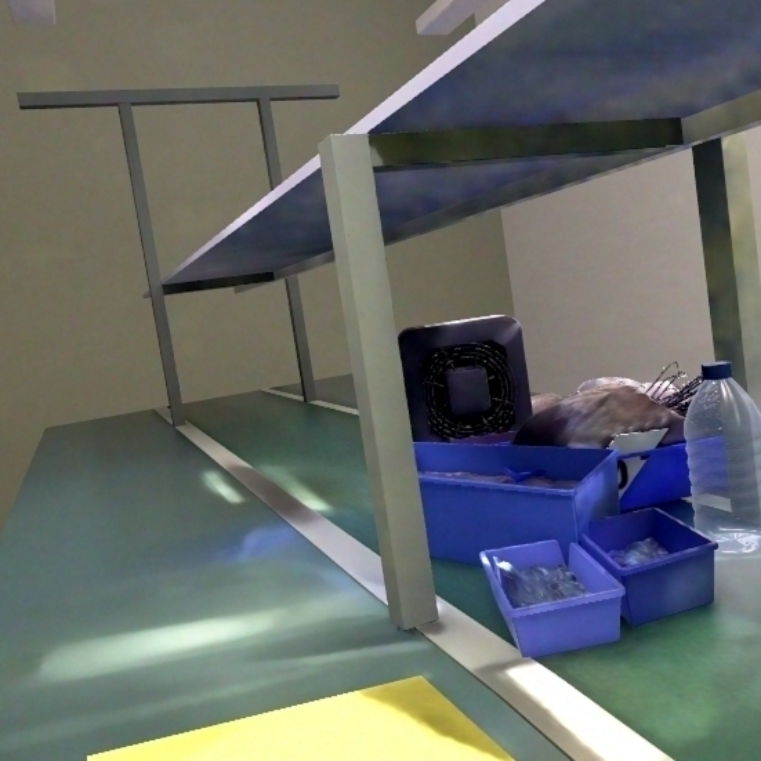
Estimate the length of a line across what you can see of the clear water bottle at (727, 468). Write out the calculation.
Physical span ≈ 17.6 cm
Opposite edges: (718, 380), (737, 552)
Span in pixels = √((737 - 718)² + (552 - 380)²) = 173 px
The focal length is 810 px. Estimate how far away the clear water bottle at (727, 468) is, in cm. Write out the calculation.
Distance from the camera = focal length · physical span / span in pixels = 810 · 17.6 / 173 = 82.4 cm
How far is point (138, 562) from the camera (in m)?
1.104
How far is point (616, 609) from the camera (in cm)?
66.4
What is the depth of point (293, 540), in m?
1.105
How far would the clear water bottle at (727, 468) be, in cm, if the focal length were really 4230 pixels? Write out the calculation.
Distance from the camera = focal length · physical span / span in pixels = 4230 · 17.6 / 173 = 430.3 cm
